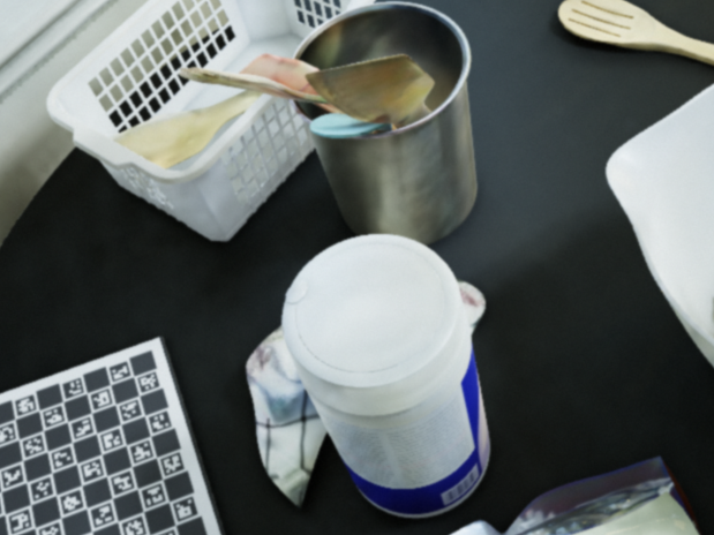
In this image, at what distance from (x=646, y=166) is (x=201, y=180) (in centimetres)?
35.5

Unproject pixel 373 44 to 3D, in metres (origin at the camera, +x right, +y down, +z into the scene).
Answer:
(0.014, -0.187, 0.801)

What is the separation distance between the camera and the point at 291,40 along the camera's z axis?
1002 mm

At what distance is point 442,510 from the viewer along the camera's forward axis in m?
0.680

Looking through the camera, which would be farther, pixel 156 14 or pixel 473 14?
pixel 473 14

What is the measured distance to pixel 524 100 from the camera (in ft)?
2.941

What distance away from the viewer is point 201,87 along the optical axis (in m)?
0.984

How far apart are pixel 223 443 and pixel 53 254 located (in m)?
0.278

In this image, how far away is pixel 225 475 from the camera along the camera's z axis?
0.740 m

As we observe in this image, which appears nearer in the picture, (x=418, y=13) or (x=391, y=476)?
(x=391, y=476)

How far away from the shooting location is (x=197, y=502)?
72.6 cm

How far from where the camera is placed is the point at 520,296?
77.8 centimetres

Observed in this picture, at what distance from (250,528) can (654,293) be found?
362 mm

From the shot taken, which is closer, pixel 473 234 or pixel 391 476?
pixel 391 476

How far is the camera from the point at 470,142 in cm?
78.0

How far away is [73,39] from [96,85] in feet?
0.210

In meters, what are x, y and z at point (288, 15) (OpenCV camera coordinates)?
(-0.071, -0.262, 0.992)
